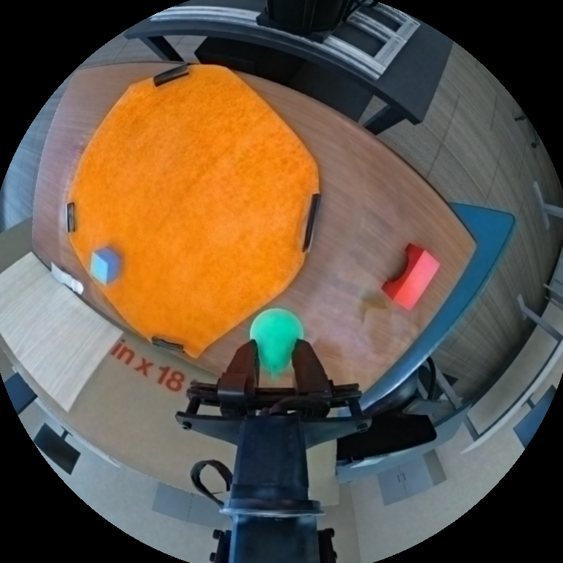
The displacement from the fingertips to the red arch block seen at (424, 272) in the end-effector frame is fourteen centimetres to the right, five centimetres up and four centimetres forward.
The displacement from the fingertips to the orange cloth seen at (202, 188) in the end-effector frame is seven centimetres to the left, twelve centimetres up and six centimetres forward.
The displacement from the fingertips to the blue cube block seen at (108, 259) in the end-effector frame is nineteen centimetres to the left, six centimetres up and five centimetres forward.
